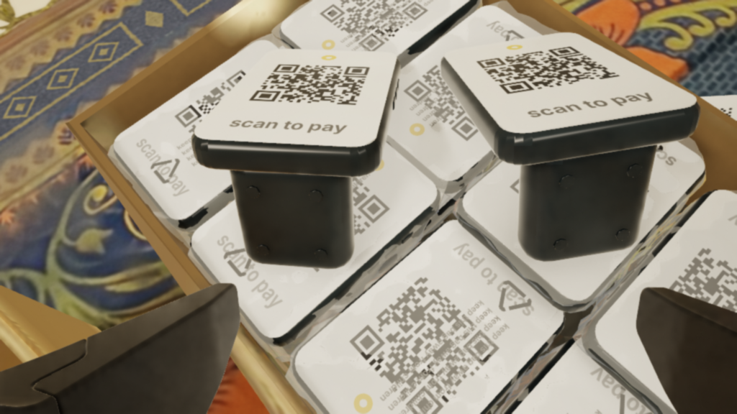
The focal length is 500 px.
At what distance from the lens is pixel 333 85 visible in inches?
12.11

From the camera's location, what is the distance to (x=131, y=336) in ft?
0.257

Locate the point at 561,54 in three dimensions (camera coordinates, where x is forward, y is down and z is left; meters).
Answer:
(0.317, -0.097, -0.123)

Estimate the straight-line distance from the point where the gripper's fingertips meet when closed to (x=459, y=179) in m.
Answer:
0.234

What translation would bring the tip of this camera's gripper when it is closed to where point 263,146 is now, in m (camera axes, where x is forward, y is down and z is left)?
(0.139, -0.053, 0.067)

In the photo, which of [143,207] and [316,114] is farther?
[143,207]

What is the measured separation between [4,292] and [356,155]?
0.297 meters

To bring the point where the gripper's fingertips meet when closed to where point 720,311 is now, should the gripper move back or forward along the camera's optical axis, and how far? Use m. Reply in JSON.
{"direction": "back", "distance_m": 0.022}

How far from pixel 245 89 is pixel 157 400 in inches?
9.89

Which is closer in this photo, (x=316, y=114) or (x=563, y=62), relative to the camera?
(x=316, y=114)

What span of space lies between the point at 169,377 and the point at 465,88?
25.3cm

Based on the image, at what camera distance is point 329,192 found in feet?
0.856

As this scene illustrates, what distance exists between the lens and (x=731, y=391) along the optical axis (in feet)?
0.256

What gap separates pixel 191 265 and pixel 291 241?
7.1 cm

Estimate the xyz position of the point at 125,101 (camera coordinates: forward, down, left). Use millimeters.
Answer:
(372, -79, 182)

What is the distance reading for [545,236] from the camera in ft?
0.882

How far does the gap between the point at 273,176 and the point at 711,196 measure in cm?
27.8

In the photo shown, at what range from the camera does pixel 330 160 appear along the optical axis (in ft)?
0.807

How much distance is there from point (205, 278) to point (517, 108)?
0.209m

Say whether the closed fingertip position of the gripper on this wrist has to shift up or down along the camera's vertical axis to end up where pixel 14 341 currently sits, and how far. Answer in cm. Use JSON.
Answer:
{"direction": "down", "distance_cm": 5.7}

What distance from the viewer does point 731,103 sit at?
1.523ft

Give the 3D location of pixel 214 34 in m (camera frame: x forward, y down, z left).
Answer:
(0.387, -0.135, 0.121)

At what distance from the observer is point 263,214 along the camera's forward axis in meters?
0.274

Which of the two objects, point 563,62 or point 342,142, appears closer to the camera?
point 342,142

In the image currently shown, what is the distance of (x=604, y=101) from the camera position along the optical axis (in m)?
0.250

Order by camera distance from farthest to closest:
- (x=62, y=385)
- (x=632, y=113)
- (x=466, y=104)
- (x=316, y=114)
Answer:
(x=466, y=104), (x=316, y=114), (x=632, y=113), (x=62, y=385)

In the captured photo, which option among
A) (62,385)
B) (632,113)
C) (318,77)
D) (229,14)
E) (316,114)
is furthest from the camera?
(229,14)
